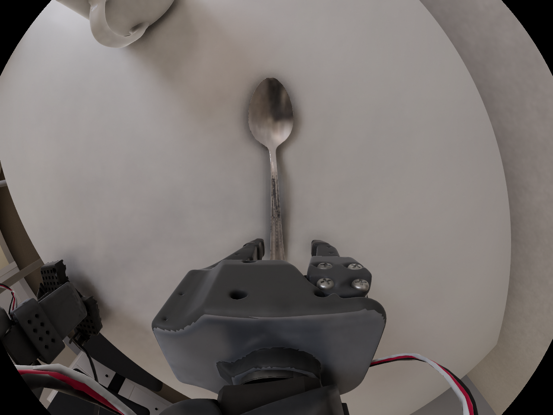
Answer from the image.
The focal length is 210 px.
1. How far does the silver spoon at (262,124) sit from the gripper fingertips? Give it in inches.
Approximately 3 inches.
2. what in-plane offset gets the end effector aligned with the spot at (468,303) in the wrist cam view
Give it in inches.
12 inches right and 6 inches down, roughly.
3. State whether the spot at (175,267) appears left or right of the gripper.
Left, I think.
4. Does the TCP fall short of the spot at (175,267) after 0.4 inches along its heading? Write 1 for yes and 0 for no.
1
